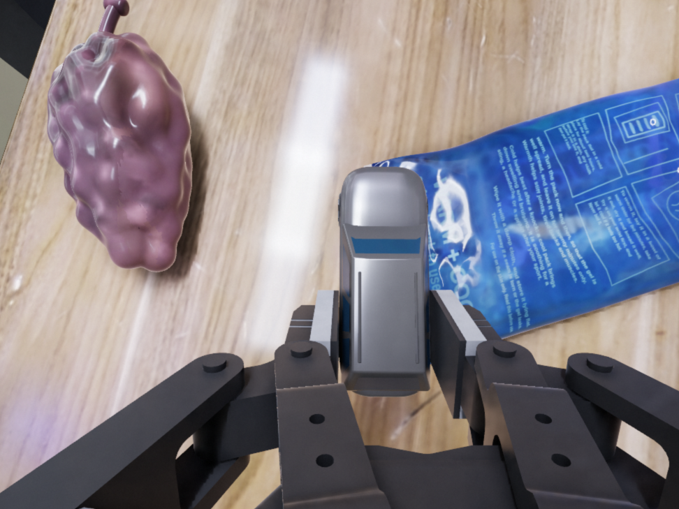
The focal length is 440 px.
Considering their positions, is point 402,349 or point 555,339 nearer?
point 402,349

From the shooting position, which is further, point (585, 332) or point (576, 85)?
point (576, 85)

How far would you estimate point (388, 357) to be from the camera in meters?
0.127

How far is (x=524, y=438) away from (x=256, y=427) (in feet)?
0.178

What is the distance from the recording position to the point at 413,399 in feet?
0.811

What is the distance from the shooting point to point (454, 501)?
0.203ft

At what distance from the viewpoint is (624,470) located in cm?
9.2

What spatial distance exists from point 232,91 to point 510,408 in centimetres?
25.9

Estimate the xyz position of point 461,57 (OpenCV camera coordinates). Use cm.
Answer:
(7.7, -12.4, 27.9)

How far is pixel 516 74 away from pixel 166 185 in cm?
21.9

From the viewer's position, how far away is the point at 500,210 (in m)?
0.245

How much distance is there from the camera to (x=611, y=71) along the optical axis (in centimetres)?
27.7

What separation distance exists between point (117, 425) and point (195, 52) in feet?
0.868

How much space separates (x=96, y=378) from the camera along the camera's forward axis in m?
0.250

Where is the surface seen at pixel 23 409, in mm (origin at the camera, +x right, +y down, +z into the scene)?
(-177, 87, 248)

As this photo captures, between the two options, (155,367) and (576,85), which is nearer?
(155,367)

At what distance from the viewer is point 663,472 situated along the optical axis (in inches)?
9.47
